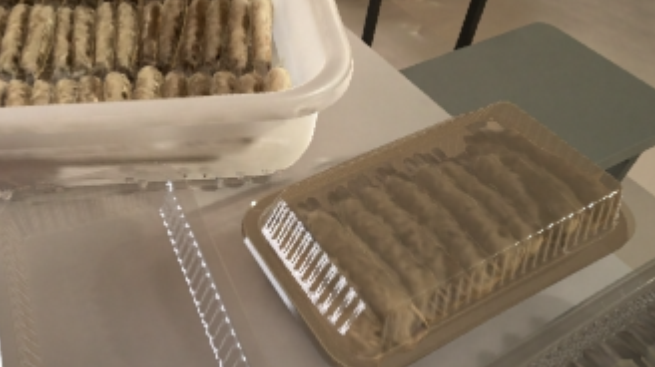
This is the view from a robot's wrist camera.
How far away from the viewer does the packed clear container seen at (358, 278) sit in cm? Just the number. 27.0
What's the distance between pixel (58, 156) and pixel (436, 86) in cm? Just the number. 80.4
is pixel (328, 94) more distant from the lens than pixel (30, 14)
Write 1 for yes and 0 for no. 0
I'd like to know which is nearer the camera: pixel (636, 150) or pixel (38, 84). pixel (38, 84)
